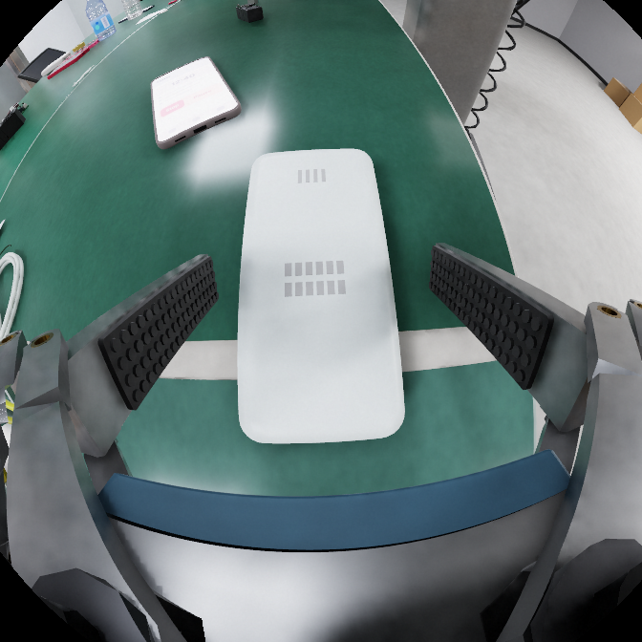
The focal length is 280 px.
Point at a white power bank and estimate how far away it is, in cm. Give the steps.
Pixel: (295, 337)
Endpoints: (238, 301), (393, 291)
Span in pixels = sqrt((393 - 238)**2 + (301 - 291)**2) = 155 px
Actual span ~ 6.6 cm
Distance from the camera = focal length * actual span / span in pixels = 280 * 6.6 / 155 = 11.9 cm
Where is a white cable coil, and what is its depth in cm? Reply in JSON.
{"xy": [15, 288], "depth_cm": 13.9}
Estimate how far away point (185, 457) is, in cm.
12.2
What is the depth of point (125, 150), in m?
0.185
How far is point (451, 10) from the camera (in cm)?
21.3
